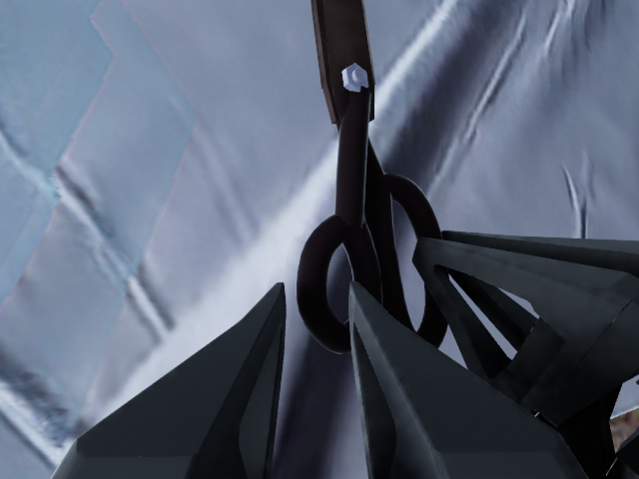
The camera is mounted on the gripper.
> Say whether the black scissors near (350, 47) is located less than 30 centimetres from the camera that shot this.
yes
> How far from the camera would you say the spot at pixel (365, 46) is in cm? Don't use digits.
fourteen centimetres
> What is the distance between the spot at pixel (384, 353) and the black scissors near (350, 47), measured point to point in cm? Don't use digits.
thirteen centimetres
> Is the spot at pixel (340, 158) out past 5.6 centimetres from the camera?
yes
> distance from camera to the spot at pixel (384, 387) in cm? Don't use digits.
six centimetres
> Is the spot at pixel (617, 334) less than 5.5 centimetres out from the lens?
no
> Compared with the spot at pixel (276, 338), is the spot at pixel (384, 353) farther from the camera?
no
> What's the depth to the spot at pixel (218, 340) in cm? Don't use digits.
seven centimetres
